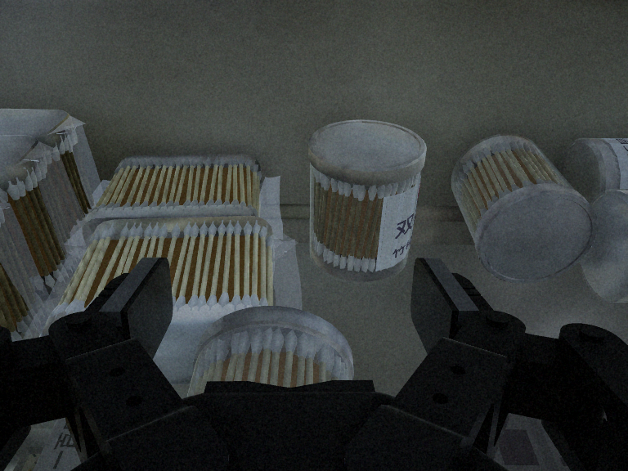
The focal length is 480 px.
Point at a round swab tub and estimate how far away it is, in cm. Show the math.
Location: (369, 227)
Edge pixels: (367, 120), (367, 283)
Size in the image = 283 - 120 = 163 px
Actual size: about 8.9 cm
Distance = focal length * actual size / size in the image = 480 * 8.9 / 163 = 26.2 cm
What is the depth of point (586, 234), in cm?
24.6
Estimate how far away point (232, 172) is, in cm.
29.8
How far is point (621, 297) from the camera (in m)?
0.23
